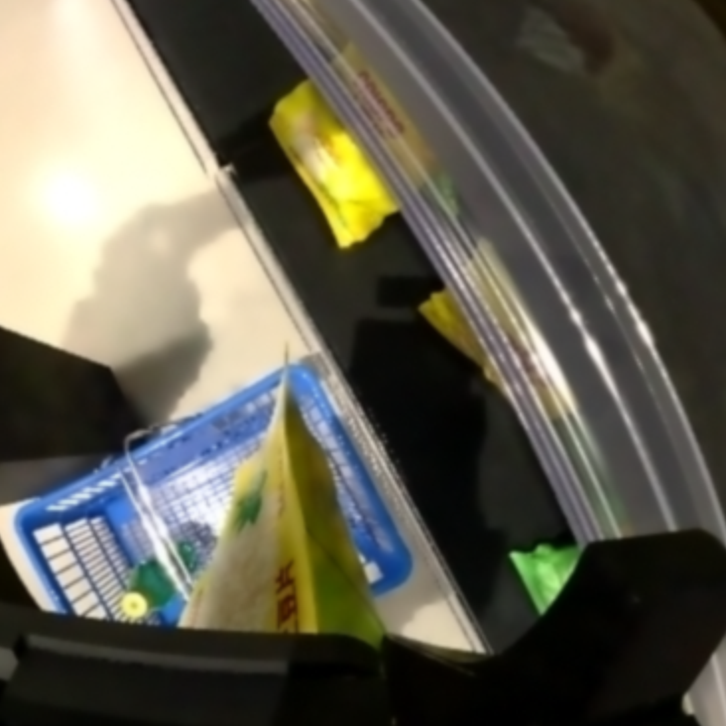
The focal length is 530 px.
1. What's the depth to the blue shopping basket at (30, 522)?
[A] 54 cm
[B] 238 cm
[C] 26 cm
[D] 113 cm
A
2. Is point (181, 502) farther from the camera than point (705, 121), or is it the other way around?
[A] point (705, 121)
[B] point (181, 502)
B
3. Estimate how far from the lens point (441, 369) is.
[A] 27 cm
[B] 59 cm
B
